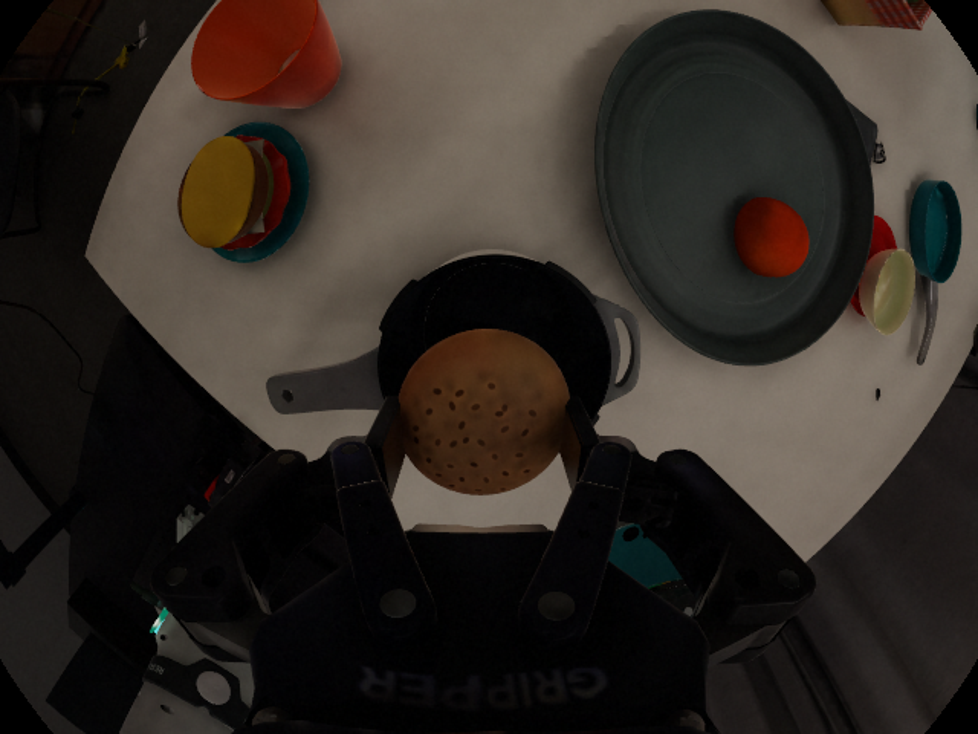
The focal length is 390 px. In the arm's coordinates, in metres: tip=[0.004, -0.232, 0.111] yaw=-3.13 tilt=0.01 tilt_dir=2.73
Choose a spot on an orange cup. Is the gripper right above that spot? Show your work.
Orange cup: at (231, 58)
Where the gripper would land: (484, 333)
Offset right in the image ≈ -0.152 m
Offset up in the image ≈ 0.193 m
Image right, in the arm's axes = (cos(yaw), sin(yaw)) = (cos(-3.13), sin(-3.13)) = (-1.000, -0.012)
Image up, in the arm's axes = (-sin(yaw), cos(yaw)) = (0.012, -1.000)
Move = offset right × image right + offset up × image up = -0.152 × (-1.000, -0.012) + 0.193 × (0.012, -1.000) = (0.154, -0.191) m
Target = tip + move = (0.004, -0.232) + (0.154, -0.191) = (0.158, -0.423) m
Distance to move = √(0.154² + (-0.191)²) = 0.245 m
Lined up (within 0.02 m)? 0.245 ≥ 0.02, so no
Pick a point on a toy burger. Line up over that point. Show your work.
Toy burger: at (210, 216)
Where the gripper would land: (484, 333)
Offset right in the image ≈ -0.165 m
Offset up in the image ≈ 0.092 m
Image right, in the arm's axes = (cos(yaw), sin(yaw)) = (cos(-3.13), sin(-3.13)) = (-1.000, -0.012)
Image up, in the arm's axes = (-sin(yaw), cos(yaw)) = (0.012, -1.000)
Move = offset right × image right + offset up × image up = -0.165 × (-1.000, -0.012) + 0.092 × (0.012, -1.000) = (0.166, -0.090) m
Target = tip + move = (0.004, -0.232) + (0.166, -0.090) = (0.170, -0.322) m
Distance to move = √(0.166² + (-0.090)²) = 0.189 m
Already lined up (within 0.02 m)? 0.189 ≥ 0.02, so no
